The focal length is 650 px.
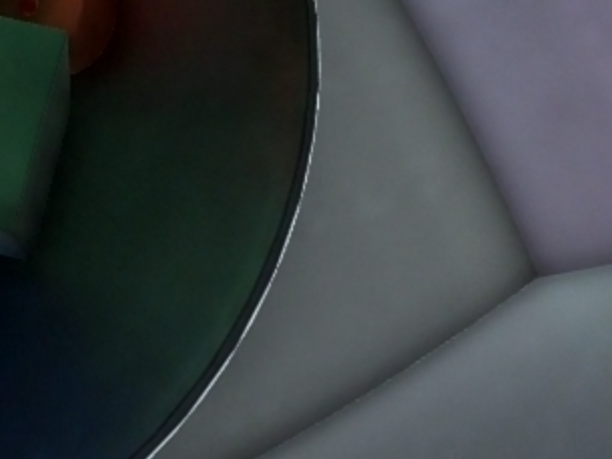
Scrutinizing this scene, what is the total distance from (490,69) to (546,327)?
0.07 m

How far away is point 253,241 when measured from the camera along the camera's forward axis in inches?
3.78

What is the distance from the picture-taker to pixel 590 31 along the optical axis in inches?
5.61

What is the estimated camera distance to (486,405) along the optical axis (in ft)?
0.41

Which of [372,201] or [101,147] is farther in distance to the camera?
[372,201]

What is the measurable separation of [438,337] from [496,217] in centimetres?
4.3

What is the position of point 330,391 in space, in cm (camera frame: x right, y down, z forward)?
(0.7, 4.3, 16.6)

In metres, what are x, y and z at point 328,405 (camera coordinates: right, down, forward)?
(0.006, 0.046, 0.165)

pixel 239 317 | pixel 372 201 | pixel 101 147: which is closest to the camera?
pixel 239 317

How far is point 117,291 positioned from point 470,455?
76 millimetres

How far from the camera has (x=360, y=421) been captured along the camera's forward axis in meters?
0.15

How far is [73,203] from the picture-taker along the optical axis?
14.6cm

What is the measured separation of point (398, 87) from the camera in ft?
0.62

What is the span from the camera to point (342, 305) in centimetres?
17.1

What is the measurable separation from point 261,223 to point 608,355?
0.07 m

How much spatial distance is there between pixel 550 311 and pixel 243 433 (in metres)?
0.08

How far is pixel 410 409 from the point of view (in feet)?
0.47

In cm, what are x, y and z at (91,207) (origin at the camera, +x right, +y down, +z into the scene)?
(-5.0, -0.5, 14.4)

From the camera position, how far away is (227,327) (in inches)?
3.35

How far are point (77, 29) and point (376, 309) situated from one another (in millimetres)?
105

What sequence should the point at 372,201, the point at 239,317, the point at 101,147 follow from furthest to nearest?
1. the point at 372,201
2. the point at 101,147
3. the point at 239,317

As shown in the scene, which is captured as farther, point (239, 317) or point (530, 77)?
point (530, 77)
